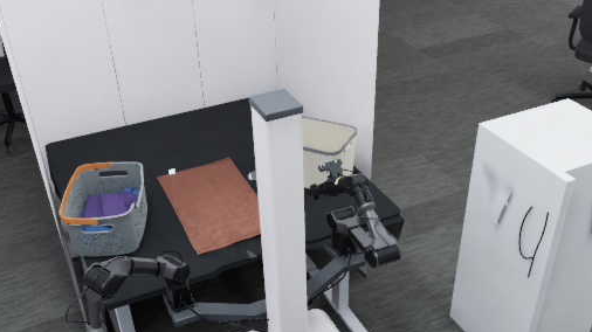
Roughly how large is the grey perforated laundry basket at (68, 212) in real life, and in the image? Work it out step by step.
True size ≈ 34.1 cm
Opposite edges: (59, 209), (147, 209)
Size in pixels = 147 − 59 = 88 px
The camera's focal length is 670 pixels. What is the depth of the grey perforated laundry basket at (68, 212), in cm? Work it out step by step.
Distance from the camera = focal length × true size ÷ size in pixels = 670 × 34.1 ÷ 88 = 259.6 cm
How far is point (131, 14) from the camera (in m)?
3.050
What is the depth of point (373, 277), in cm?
344.4
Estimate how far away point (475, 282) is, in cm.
292.1
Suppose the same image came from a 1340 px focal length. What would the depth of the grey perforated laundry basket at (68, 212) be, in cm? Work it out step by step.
Distance from the camera = focal length × true size ÷ size in pixels = 1340 × 34.1 ÷ 88 = 519.2 cm
